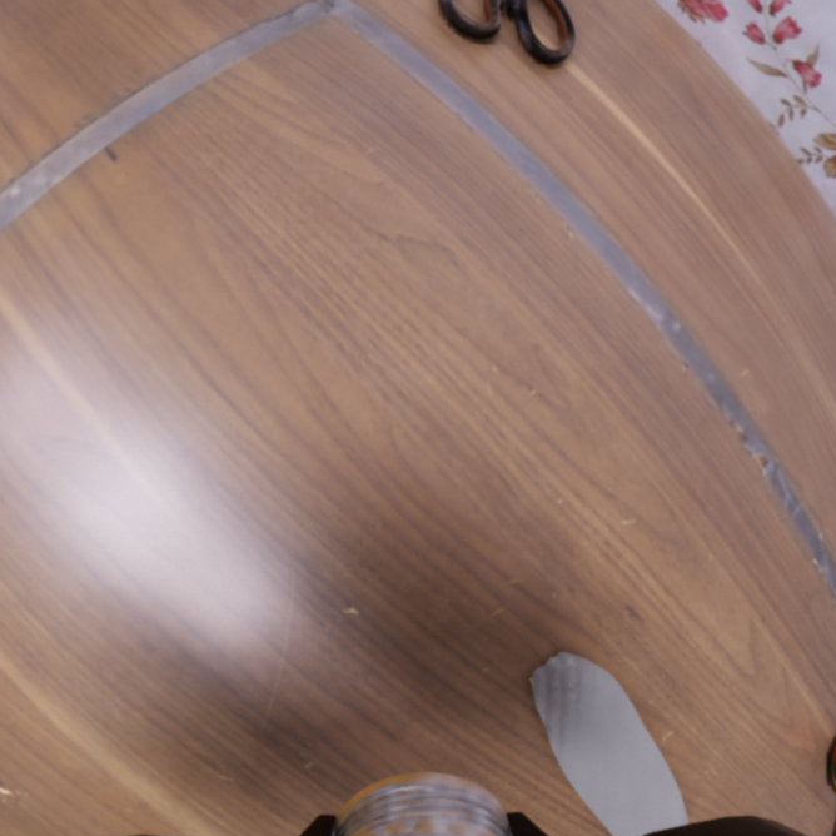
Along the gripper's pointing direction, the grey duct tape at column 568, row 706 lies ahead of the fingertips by 5.3 inches.
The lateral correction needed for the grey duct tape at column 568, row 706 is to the right.
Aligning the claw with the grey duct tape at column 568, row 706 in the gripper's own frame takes 3.2 inches right and 1.9 inches down.
